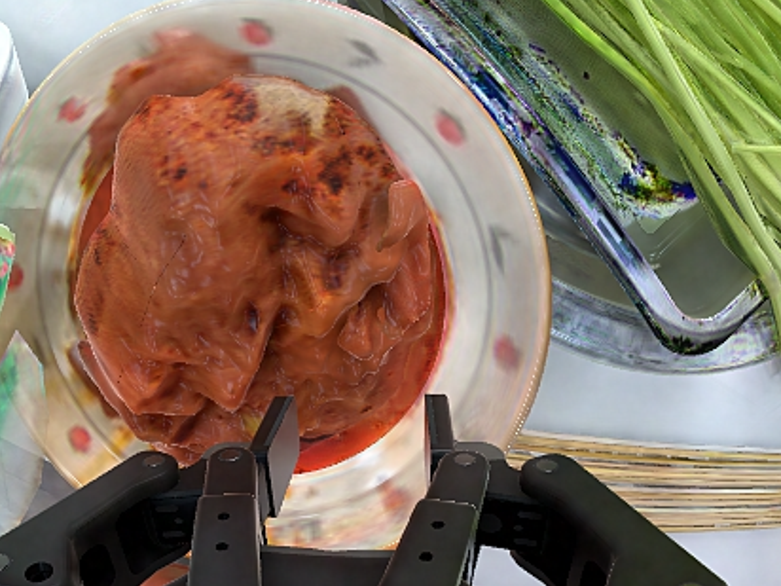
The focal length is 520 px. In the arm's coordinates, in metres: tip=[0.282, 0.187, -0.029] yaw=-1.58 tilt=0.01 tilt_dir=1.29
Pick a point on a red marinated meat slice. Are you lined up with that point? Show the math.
Red marinated meat slice: at (404, 304)
Going straight down, the gripper lands at: (369, 373)
Error right in the picture ≈ 0.015 m
Error up in the picture ≈ 0.030 m
Picture right, in the arm's axes = (cos(yaw), sin(yaw)) = (cos(-1.58), sin(-1.58)) = (-0.009, -1.000)
Picture up, in the arm's axes = (-sin(yaw), cos(yaw)) = (1.000, -0.009)
Move = error right * picture right + error up * picture up = 0.015 * (-0.009, -1.000) + 0.030 * (1.000, -0.009) = (0.030, -0.015) m
Goal = tip + move = (0.282, 0.187) + (0.030, -0.015) = (0.312, 0.172) m
Distance to move = sqrt(0.030^2 + (-0.015)^2) = 0.034 m
Lined up (within 0.02 m)? 0.034 >= 0.02, so no
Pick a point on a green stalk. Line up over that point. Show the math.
Green stalk: at (647, 25)
Going straight down, the gripper lands at: (369, 373)
Error right in the picture ≈ 0.103 m
Error up in the picture ≈ 0.131 m
Picture right, in the arm's axes = (cos(yaw), sin(yaw)) = (cos(-1.58), sin(-1.58)) = (-0.009, -1.000)
Picture up, in the arm's axes = (-sin(yaw), cos(yaw)) = (1.000, -0.009)
Move = error right * picture right + error up * picture up = 0.103 * (-0.009, -1.000) + 0.131 * (1.000, -0.009) = (0.130, -0.104) m
Goal = tip + move = (0.282, 0.187) + (0.130, -0.104) = (0.412, 0.083) m
Distance to move = sqrt(0.130^2 + (-0.104)^2) = 0.166 m
Already lined up (within 0.02 m)? 0.166 >= 0.02, so no
